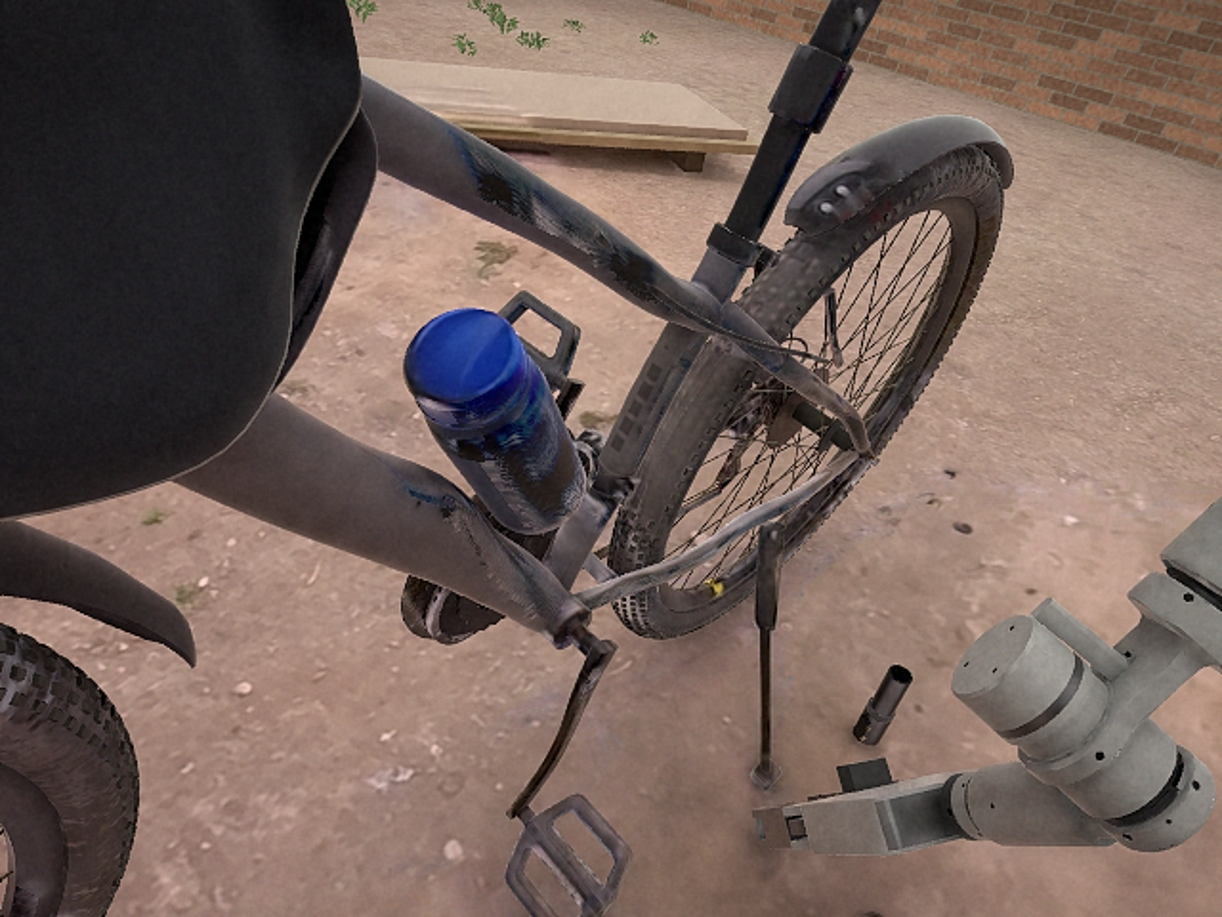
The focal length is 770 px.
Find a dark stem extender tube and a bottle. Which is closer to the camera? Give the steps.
Dark stem extender tube: at (881, 709), depth ~ 92.2 cm
Bottle: at (535, 478), depth ~ 45.5 cm
Compare the depths: 45.5 < 92.2
Closer: bottle
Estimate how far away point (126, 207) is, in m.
0.173
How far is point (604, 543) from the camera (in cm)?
117.0
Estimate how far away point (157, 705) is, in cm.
84.3
